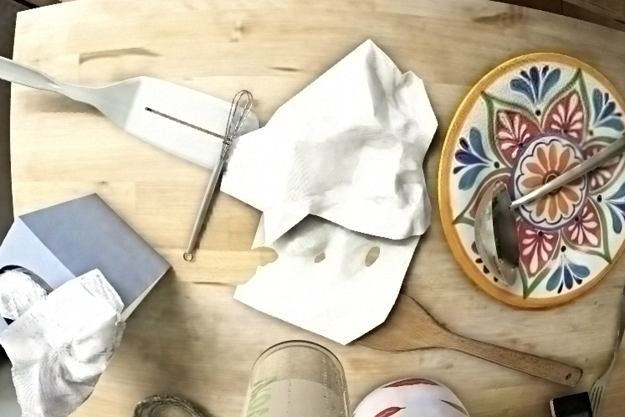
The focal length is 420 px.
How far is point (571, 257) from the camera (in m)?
0.40
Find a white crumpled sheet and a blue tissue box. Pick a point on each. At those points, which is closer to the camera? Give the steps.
White crumpled sheet: at (352, 190), depth ≈ 38.4 cm
Blue tissue box: at (80, 269), depth ≈ 28.4 cm
Depths: 28.4 < 38.4
Closer: blue tissue box
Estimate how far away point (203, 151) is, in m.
0.39
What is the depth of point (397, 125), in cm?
36.0
